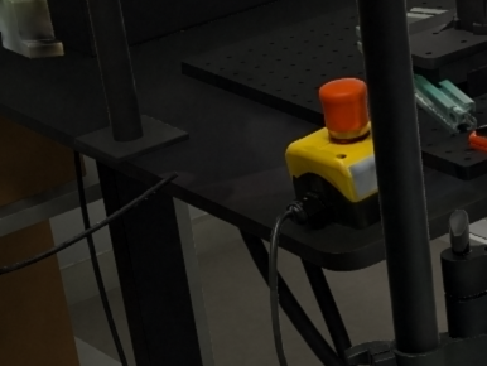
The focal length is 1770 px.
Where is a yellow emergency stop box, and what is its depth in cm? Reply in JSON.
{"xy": [343, 105], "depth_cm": 135.8}
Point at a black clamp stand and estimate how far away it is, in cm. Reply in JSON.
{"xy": [393, 48], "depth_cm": 99.0}
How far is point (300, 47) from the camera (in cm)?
176.2
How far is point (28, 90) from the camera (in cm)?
177.2
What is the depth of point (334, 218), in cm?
139.0
